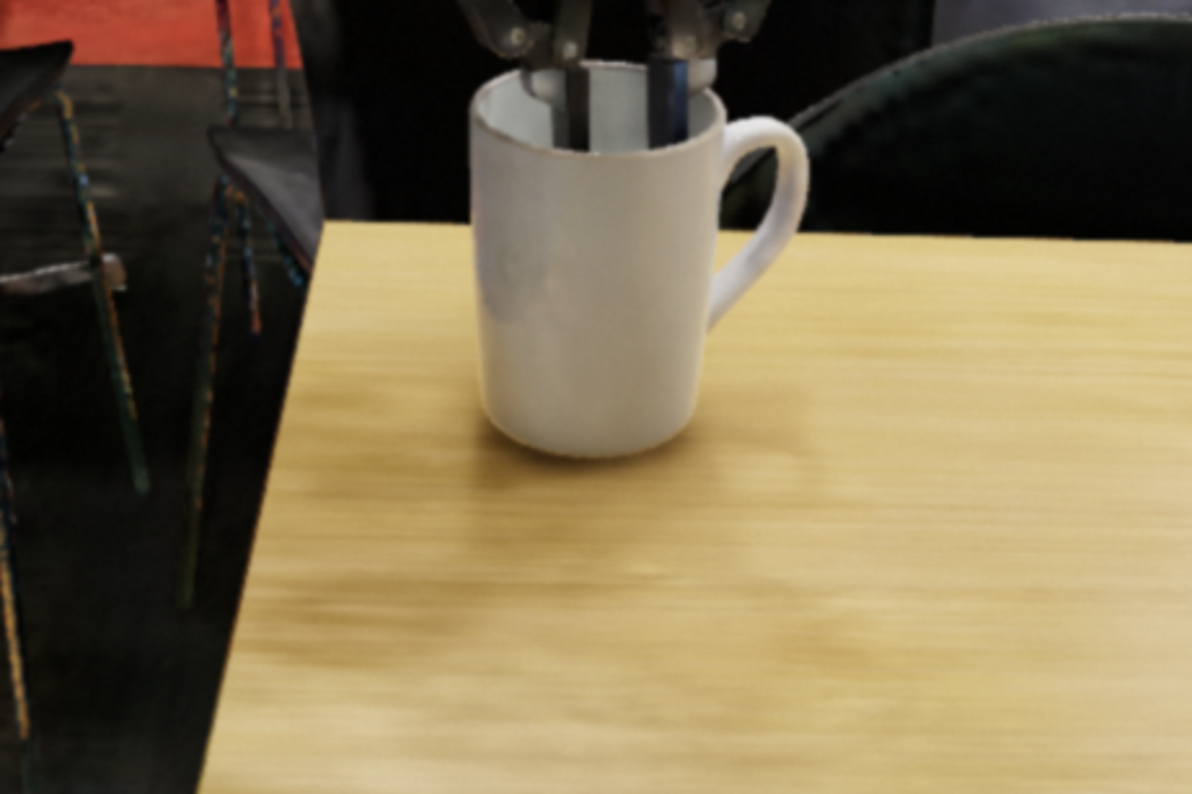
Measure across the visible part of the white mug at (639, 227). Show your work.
Real span ≈ 14.2 cm
Edge pixels: (639, 64), (639, 451)
Span in pixels = 451 − 64 = 387 px
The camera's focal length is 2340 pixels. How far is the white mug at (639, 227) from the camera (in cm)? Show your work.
Depth = focal length × real span / span in pixels = 2340 × 14.2 / 387 = 85.9 cm
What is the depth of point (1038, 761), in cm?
69.4
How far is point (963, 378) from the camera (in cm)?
91.2
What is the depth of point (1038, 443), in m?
0.87
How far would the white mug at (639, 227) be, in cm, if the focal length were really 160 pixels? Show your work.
Depth = focal length × real span / span in pixels = 160 × 14.2 / 387 = 5.9 cm
